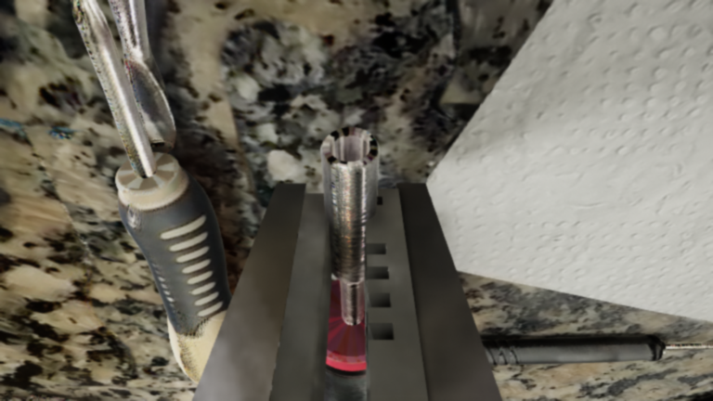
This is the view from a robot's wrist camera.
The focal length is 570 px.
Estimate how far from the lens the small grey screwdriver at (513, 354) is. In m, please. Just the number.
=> 0.133
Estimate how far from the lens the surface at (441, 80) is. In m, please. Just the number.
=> 0.079
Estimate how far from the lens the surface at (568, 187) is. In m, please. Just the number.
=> 0.093
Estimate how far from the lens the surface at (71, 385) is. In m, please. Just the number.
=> 0.158
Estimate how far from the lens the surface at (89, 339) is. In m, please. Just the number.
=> 0.137
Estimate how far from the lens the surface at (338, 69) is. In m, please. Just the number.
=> 0.077
